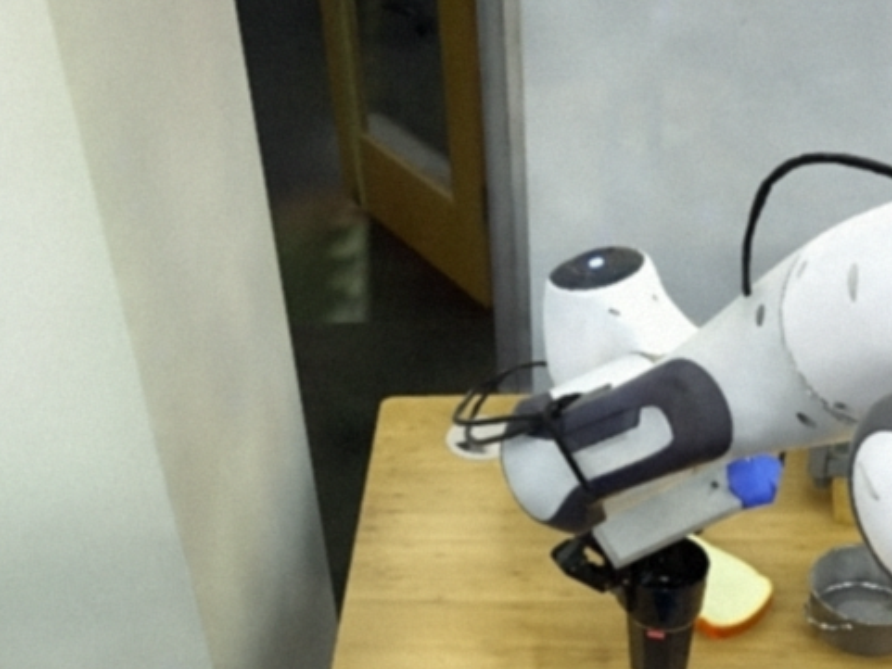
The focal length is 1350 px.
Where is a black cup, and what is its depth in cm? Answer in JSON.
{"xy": [659, 603], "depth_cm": 115.5}
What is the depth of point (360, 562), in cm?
154.4
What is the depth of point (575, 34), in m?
1.681
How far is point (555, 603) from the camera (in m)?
1.462
